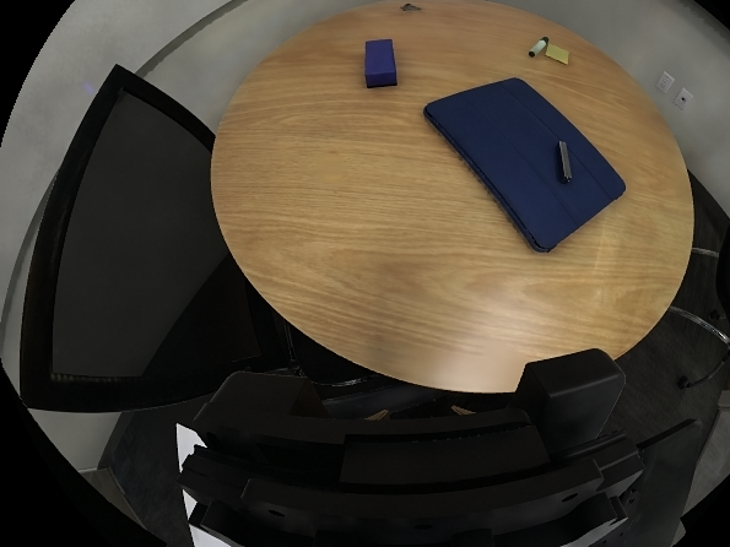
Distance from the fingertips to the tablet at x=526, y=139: 13.5 inches.
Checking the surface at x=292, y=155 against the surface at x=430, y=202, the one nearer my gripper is the surface at x=430, y=202.
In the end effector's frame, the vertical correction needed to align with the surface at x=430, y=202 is 3.6 inches up.
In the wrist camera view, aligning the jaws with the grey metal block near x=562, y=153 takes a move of 7.5 inches right and 6.4 inches up.
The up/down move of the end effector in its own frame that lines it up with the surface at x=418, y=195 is 3.9 inches up.
